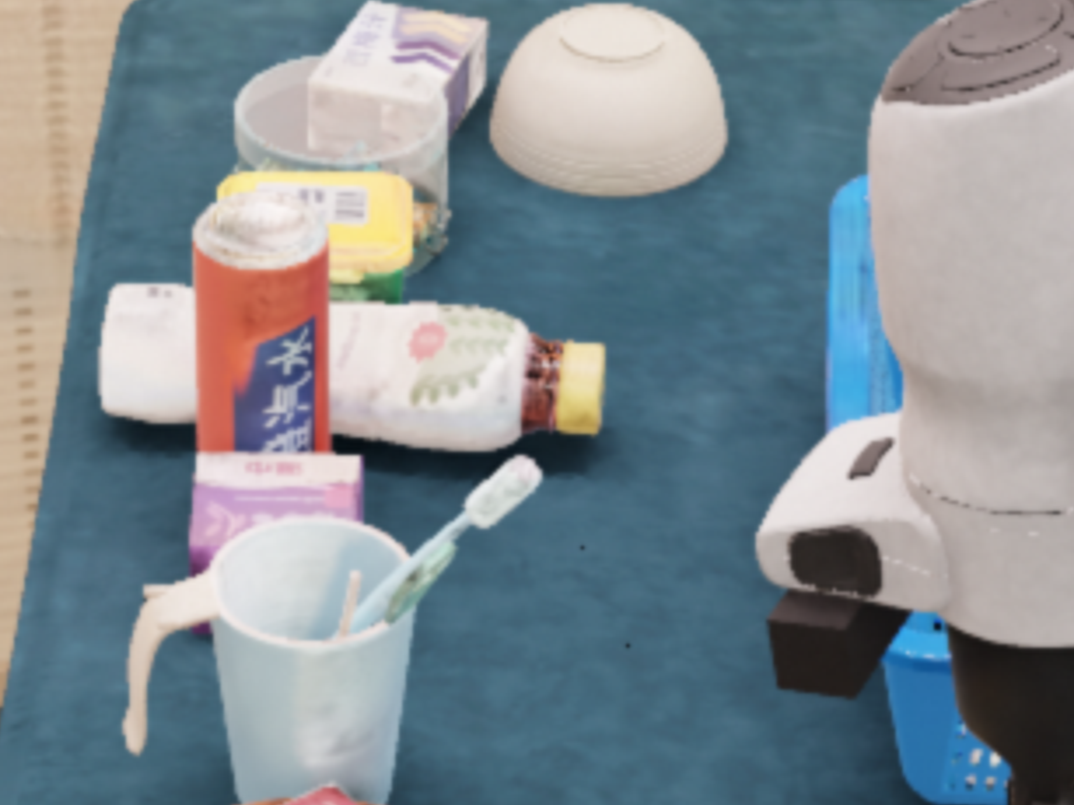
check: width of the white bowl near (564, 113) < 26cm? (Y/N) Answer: Y
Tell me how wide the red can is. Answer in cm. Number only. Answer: 5
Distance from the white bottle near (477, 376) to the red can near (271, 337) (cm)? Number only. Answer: 12
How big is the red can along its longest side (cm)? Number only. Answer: 11
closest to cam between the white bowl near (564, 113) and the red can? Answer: red can
